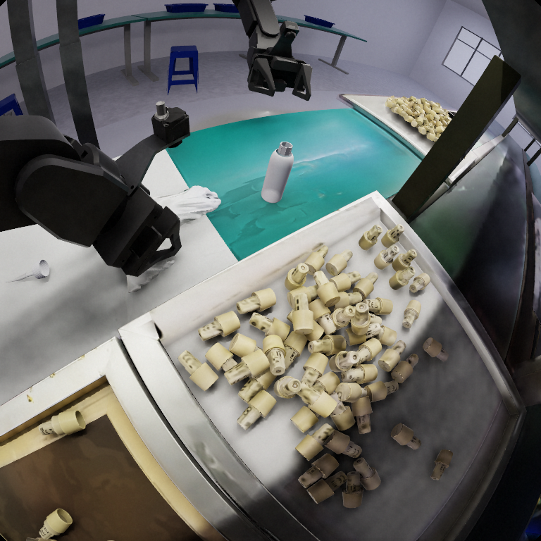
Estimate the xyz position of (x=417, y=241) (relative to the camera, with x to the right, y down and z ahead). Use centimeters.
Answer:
(23.4, -4.7, 36.8)

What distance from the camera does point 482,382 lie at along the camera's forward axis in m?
0.292

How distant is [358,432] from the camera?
231 mm

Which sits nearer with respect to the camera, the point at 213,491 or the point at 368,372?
the point at 213,491

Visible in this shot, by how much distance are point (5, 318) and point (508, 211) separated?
1.396 m

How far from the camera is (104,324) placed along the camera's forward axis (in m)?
0.231

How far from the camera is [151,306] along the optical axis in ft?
0.829

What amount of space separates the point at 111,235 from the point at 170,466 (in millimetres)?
200

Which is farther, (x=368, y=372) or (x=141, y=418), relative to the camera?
(x=368, y=372)

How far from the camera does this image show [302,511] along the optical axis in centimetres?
17.9

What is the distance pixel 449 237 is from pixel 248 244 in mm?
445

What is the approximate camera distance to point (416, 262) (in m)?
0.368

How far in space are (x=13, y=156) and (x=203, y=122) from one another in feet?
6.344

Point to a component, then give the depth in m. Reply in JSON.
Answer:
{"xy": [327, 487], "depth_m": 0.181}

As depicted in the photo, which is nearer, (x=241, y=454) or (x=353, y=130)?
(x=241, y=454)

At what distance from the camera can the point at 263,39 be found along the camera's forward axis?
1.248 feet

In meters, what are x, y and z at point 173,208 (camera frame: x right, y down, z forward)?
(-0.118, -0.076, 0.295)

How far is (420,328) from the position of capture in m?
0.312
